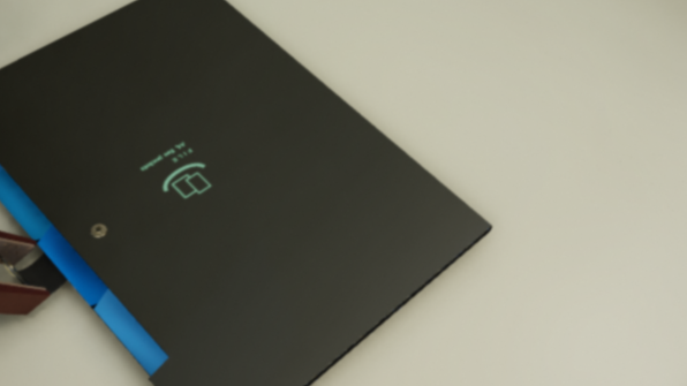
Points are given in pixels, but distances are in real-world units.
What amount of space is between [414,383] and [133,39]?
0.340m

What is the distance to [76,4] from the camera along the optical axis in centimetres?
66.8

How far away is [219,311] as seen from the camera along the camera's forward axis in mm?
511

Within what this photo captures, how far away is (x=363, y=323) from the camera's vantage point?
1.690ft

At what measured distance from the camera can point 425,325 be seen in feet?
1.779

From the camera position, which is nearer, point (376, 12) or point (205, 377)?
point (205, 377)

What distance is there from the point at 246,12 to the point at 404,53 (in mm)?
136

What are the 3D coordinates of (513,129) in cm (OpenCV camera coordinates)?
(13.4, -5.0, 64.6)

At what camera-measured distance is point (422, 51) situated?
2.240 feet

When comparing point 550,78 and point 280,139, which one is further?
point 550,78

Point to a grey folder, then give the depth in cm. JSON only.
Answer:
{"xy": [299, 199], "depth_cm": 56.5}

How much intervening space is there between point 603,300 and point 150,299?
30.6cm

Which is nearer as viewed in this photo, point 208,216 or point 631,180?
point 208,216

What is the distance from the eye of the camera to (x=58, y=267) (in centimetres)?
52.2

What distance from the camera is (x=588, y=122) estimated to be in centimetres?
65.9

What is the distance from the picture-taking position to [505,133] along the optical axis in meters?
0.643

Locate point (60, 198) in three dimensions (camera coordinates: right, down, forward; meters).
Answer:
(-0.189, 0.004, 0.549)

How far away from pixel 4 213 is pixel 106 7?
0.674ft
